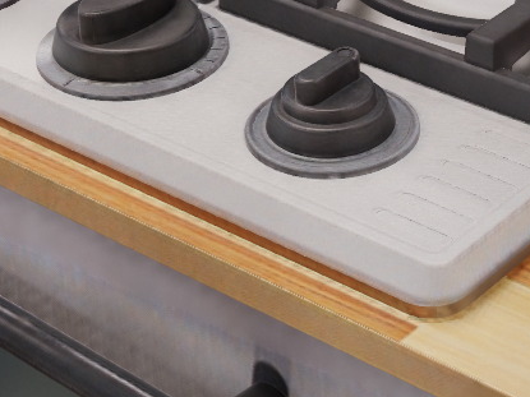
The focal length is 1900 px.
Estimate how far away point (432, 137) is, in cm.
52.8
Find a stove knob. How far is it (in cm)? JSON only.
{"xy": [136, 8], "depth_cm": 56.3}
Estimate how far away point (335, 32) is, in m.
0.569
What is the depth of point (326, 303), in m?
0.489
